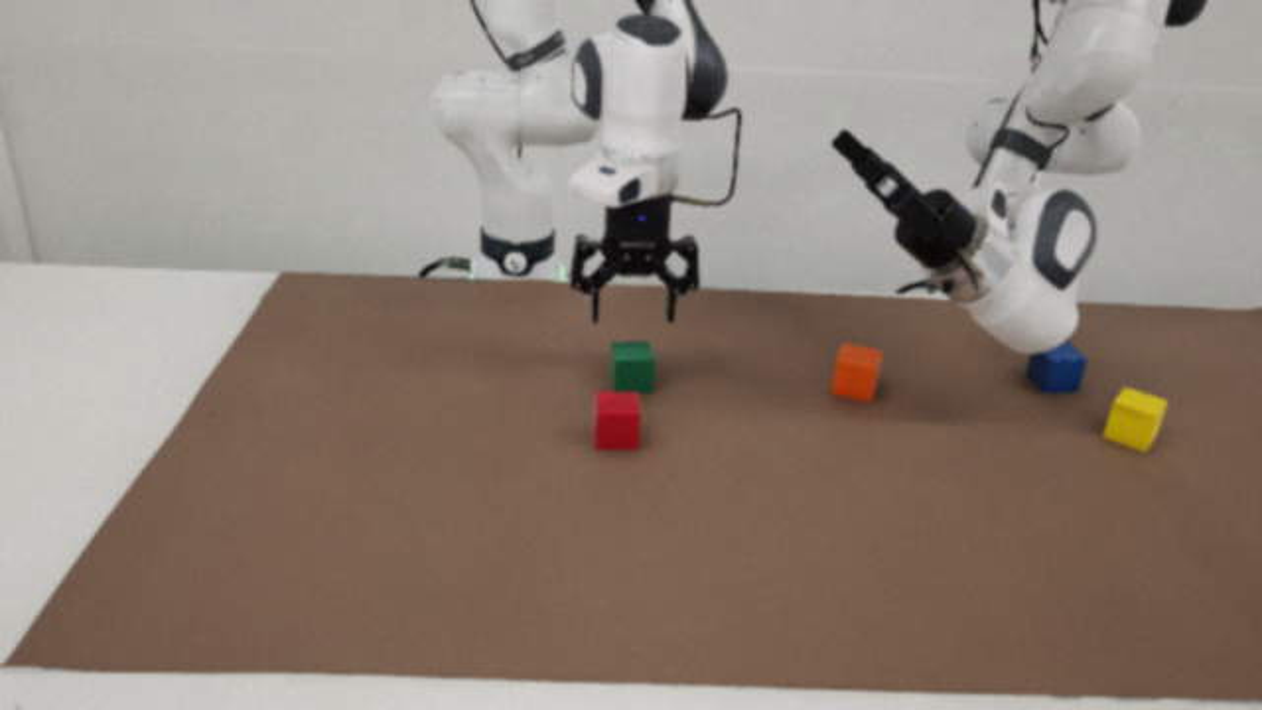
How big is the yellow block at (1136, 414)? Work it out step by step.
True size ≈ 6.5 cm
Edges: (1126, 445), (1143, 393)
Size in pixels = sqrt((1143 - 1126)^2 + (445 - 393)^2) = 55 px
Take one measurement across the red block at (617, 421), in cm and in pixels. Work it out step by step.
True size ≈ 6.3 cm
Edges: (617, 392), (617, 449)
Size in pixels = 449 - 392 = 57 px
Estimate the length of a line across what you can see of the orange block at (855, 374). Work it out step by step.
True size ≈ 6.5 cm
Edges: (851, 398), (861, 347)
Size in pixels = sqrt((861 - 851)^2 + (398 - 347)^2) = 52 px
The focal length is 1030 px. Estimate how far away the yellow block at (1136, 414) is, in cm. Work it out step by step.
Depth = focal length * true size / size in pixels = 1030 * 6.5 / 55 = 121.7 cm
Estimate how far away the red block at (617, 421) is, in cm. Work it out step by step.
Depth = focal length * true size / size in pixels = 1030 * 6.3 / 57 = 113.8 cm
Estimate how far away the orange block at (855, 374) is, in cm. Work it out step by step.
Depth = focal length * true size / size in pixels = 1030 * 6.5 / 52 = 128.8 cm
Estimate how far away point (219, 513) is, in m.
1.02
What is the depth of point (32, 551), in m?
0.96
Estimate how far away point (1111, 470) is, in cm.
116.2
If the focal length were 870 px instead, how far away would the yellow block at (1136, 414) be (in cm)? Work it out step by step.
Depth = focal length * true size / size in pixels = 870 * 6.5 / 55 = 102.8 cm
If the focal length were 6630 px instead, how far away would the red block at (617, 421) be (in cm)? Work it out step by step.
Depth = focal length * true size / size in pixels = 6630 * 6.3 / 57 = 732.8 cm
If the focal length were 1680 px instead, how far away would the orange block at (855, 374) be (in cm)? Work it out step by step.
Depth = focal length * true size / size in pixels = 1680 * 6.5 / 52 = 210.0 cm
